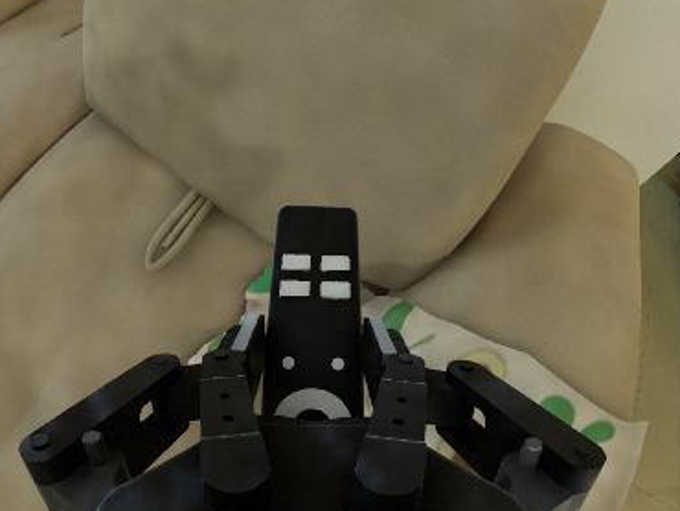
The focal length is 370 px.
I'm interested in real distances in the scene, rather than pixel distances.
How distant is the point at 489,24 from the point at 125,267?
414 millimetres

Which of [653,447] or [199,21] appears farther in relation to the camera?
[653,447]

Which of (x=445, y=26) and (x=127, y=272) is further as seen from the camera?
(x=127, y=272)

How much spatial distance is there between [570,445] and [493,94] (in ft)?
0.77

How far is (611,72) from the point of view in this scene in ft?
1.85

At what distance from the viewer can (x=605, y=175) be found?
1.146ft

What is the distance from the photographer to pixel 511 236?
0.31 m

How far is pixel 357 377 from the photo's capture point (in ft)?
0.48

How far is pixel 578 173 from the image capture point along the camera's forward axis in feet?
1.14

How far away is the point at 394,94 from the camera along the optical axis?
260mm

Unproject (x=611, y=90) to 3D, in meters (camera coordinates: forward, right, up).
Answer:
(0.590, 0.570, 0.352)

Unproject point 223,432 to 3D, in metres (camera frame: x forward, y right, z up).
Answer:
(0.066, -0.023, -0.035)

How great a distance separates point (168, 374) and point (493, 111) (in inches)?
10.07

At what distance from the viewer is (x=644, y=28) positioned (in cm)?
45.1

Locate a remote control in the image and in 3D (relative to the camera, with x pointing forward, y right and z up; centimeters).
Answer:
(307, 361), at (14.7, -1.3, -4.3)

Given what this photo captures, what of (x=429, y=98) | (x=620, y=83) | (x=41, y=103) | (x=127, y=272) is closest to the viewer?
(x=429, y=98)

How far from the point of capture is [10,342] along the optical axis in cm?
31.1

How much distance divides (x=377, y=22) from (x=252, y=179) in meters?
0.20
